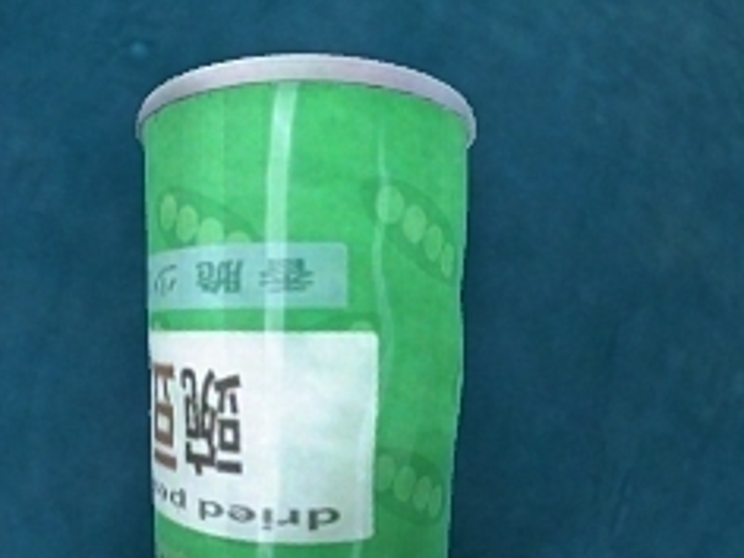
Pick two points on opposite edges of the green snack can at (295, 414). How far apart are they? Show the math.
Physical size: about 5.5 cm
Opposite edges: (151, 414), (456, 414)
Apparent size = 456 - 151 = 305 px
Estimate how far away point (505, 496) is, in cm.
16.8
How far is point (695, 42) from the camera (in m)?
0.16
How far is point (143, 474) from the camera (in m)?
0.17
